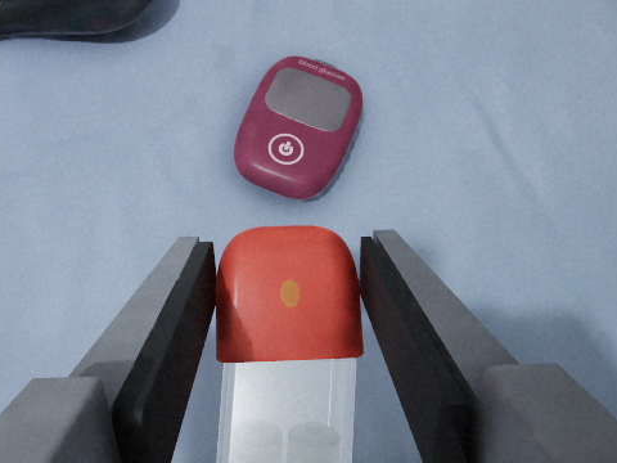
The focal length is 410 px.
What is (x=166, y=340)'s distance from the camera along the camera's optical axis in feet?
0.16

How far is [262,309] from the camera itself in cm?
7.4

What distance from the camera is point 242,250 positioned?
0.250ft

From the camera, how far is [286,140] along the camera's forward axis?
19.5 centimetres

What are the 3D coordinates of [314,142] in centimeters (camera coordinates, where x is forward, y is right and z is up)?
(19.7, 0.2, 4.3)

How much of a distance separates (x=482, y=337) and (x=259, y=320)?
3.8 centimetres

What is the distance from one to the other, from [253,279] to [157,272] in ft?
0.06

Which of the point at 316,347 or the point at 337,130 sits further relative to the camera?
the point at 337,130

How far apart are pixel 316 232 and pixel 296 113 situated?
0.442ft

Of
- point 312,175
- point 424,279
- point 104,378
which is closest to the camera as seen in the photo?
point 104,378

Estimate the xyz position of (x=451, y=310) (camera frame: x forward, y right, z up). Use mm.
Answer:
(54, 18, -10)

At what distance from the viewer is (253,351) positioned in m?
0.07

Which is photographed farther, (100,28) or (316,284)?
(100,28)

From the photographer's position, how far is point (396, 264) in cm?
6.8

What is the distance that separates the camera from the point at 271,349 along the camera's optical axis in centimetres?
7.3

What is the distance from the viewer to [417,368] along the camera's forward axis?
0.05 m
